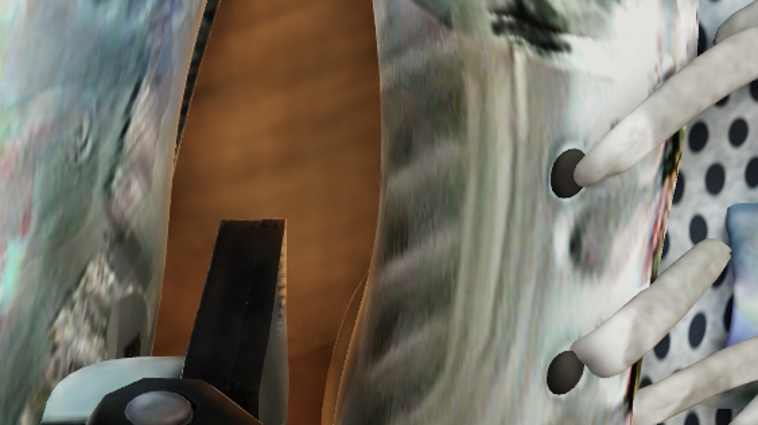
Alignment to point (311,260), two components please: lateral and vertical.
left by 43 millimeters, down by 32 millimeters
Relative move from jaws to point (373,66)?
left by 33 millimeters, up by 4 millimeters, forward by 54 millimeters
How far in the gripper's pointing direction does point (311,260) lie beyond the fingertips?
61 millimeters
